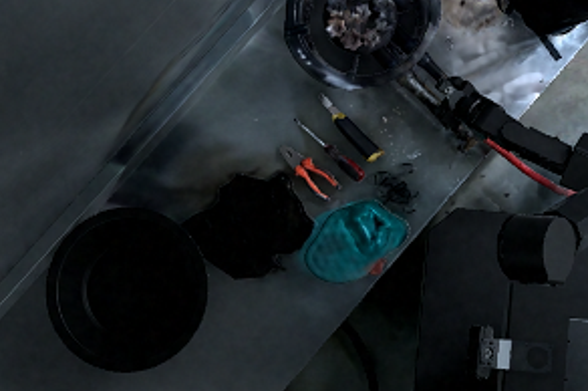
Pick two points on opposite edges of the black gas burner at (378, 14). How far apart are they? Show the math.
Physical span ~ 34.0 cm
Edge pixels: (286, 0), (438, 24)
Apparent span = sqrt((438 - 286)**2 + (24 - 0)**2) = 154 px
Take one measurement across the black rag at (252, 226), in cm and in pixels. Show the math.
Physical span ~ 24.4 cm
Edge pixels: (212, 263), (293, 190)
Apparent span = sqrt((293 - 212)**2 + (263 - 190)**2) = 109 px
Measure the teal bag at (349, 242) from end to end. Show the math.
Physical span ~ 21.9 cm
Edge pixels: (313, 273), (388, 211)
Apparent span = sqrt((388 - 313)**2 + (273 - 211)**2) = 97 px
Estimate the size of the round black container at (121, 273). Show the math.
Physical span ~ 35.4 cm
Edge pixels: (127, 207), (127, 372)
Apparent span = 372 - 207 = 165 px
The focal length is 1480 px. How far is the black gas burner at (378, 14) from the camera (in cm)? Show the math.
Distance = focal length * physical span / apparent span = 1480 * 34.0 / 154 = 326.8 cm
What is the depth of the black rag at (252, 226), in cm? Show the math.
Distance = focal length * physical span / apparent span = 1480 * 24.4 / 109 = 331.3 cm
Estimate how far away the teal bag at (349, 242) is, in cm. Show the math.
Distance = focal length * physical span / apparent span = 1480 * 21.9 / 97 = 334.1 cm
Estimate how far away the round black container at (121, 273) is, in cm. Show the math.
Distance = focal length * physical span / apparent span = 1480 * 35.4 / 165 = 317.5 cm
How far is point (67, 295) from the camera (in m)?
3.27
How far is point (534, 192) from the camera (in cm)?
379.2
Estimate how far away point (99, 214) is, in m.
3.26
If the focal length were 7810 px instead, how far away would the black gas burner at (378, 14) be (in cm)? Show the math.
Distance = focal length * physical span / apparent span = 7810 * 34.0 / 154 = 1724.3 cm
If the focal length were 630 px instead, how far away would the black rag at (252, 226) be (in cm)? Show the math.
Distance = focal length * physical span / apparent span = 630 * 24.4 / 109 = 141.0 cm
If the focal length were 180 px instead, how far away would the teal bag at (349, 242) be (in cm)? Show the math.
Distance = focal length * physical span / apparent span = 180 * 21.9 / 97 = 40.6 cm
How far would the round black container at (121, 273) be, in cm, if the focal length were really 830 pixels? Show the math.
Distance = focal length * physical span / apparent span = 830 * 35.4 / 165 = 178.1 cm
